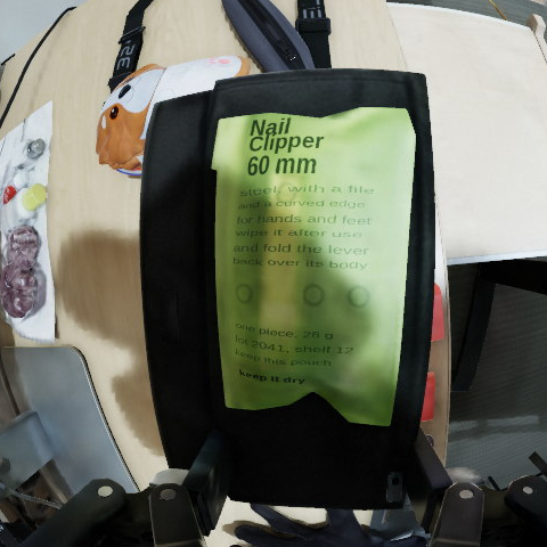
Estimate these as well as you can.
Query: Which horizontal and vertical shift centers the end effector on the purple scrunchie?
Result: 330 mm left and 62 mm up
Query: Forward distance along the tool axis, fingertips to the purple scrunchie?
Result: 100 mm
